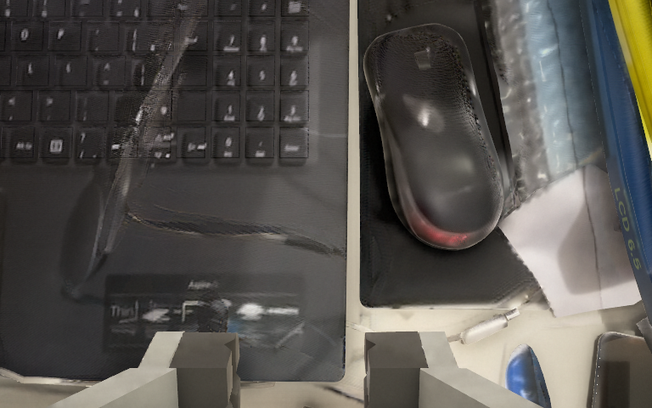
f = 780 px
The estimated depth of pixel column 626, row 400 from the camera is 37 centimetres.
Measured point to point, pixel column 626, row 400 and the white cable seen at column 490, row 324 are 7 centimetres apart.
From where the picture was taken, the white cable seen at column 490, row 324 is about 38 centimetres away.
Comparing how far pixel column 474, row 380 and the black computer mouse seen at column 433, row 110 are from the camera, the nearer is pixel column 474, row 380.
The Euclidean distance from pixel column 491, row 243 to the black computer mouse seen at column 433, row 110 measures 7 centimetres.
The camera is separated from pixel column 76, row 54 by 39 centimetres.
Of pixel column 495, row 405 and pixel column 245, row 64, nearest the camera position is pixel column 495, row 405.
